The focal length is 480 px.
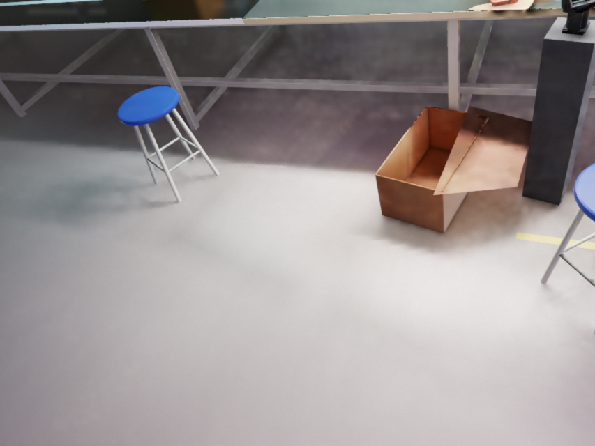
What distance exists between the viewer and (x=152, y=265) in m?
2.106

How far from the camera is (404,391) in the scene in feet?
4.820

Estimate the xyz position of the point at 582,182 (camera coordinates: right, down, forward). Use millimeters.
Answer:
(778, -109, 1287)

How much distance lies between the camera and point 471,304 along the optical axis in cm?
161.7

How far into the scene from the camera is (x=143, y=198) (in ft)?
8.052

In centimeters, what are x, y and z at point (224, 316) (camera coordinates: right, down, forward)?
(-27.0, 35.1, 182.8)

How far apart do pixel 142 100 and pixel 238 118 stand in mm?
679

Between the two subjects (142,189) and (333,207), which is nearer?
(333,207)

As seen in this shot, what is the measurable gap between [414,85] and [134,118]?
1345mm

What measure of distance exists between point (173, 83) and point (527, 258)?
6.317ft

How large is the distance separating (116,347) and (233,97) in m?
1.668

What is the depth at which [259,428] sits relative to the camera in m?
1.501

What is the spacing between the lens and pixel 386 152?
2267mm

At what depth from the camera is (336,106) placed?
2.634 meters

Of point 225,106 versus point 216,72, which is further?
point 216,72

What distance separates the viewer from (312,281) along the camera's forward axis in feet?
6.048

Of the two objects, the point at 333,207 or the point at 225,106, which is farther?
the point at 225,106

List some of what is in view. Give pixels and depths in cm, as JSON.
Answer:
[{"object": "beige sheet", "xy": [524, 6], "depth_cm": 157.8}, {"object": "brown box", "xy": [439, 168], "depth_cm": 210.2}]
